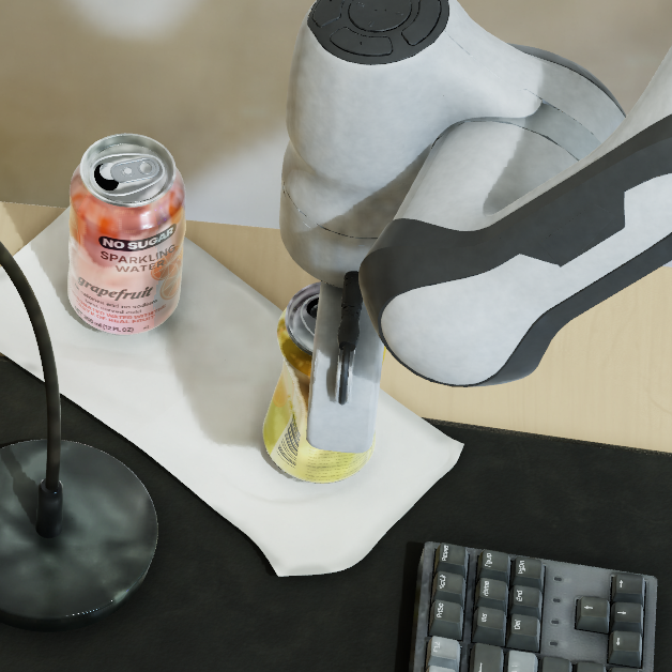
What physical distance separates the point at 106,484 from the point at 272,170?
65.1cm

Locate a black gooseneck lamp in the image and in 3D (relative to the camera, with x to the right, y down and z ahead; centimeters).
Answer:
(21, 544), at (-17.5, 11.6, 218.0)

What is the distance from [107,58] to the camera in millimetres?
2740

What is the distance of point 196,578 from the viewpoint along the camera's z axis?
219.9 centimetres

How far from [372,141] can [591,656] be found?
35.6cm

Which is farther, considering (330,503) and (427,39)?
(330,503)

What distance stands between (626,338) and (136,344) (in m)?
0.290

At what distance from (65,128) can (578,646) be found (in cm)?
78.6

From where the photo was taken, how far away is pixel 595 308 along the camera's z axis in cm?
233.8

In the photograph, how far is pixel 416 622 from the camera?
216.3 cm

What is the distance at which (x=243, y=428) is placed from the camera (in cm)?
226.0

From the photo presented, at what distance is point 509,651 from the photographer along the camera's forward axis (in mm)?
2144

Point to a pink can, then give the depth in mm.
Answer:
[124,246], 2223 mm

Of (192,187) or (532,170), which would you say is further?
(192,187)

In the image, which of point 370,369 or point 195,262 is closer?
point 370,369

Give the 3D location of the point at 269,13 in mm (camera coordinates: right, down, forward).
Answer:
(-46, -221, 2692)

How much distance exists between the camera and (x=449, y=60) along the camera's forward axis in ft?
6.380

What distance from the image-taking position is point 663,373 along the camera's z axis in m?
2.312

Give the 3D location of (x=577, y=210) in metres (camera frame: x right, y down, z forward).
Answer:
(0.113, -0.059, 1.842)
